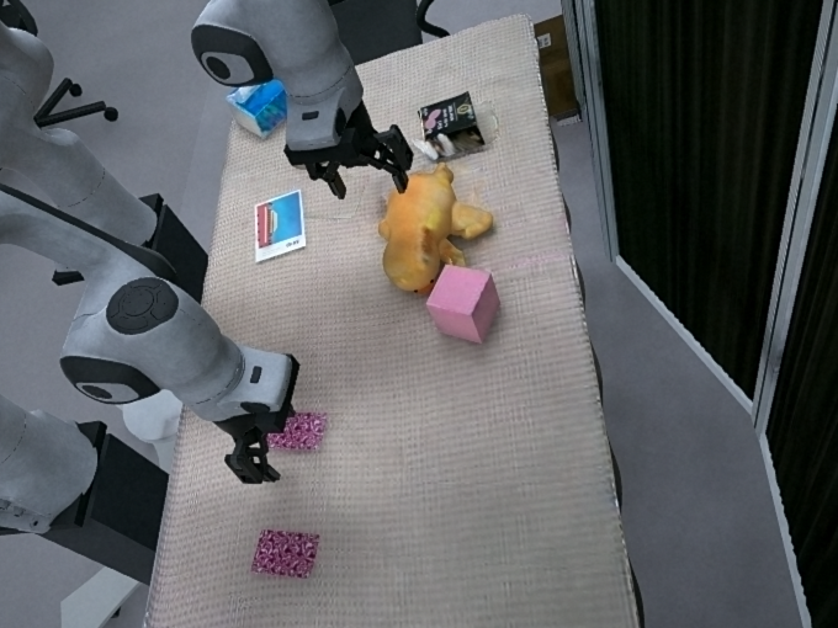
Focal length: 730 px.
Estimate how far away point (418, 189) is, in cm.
108.4
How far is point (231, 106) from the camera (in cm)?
145.1
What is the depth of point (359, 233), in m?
1.21
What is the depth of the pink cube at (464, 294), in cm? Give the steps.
Physical size ~ 9.9 cm
Opposite edges: (454, 335), (472, 268)
Apparent size = sqrt((472 - 454)**2 + (335 - 268)**2) = 69 px
Distance = focal length * physical size / apparent size = 730 * 9.9 / 69 = 104.7 cm
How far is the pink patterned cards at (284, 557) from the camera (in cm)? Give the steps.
Physical size ~ 5.7 cm
Opposite edges: (282, 576), (287, 532)
Apparent size = sqrt((287 - 282)**2 + (576 - 532)**2) = 44 px
Distance = focal length * physical size / apparent size = 730 * 5.7 / 44 = 94.6 cm
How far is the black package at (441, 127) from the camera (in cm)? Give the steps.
Physical size ~ 9.1 cm
Opposite edges: (422, 134), (476, 117)
Apparent size = sqrt((476 - 422)**2 + (134 - 117)**2) = 57 px
Distance = focal length * physical size / apparent size = 730 * 9.1 / 57 = 116.5 cm
